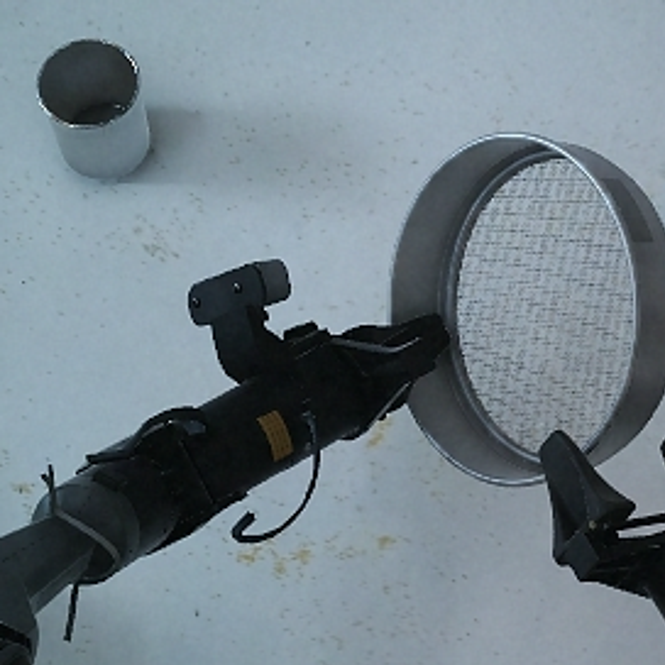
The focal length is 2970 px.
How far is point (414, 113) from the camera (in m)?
2.070
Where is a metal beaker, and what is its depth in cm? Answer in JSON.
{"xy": [96, 113], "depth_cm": 206.3}
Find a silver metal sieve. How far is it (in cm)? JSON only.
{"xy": [465, 191], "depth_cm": 181.2}
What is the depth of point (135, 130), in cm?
201.0
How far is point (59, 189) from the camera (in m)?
2.041
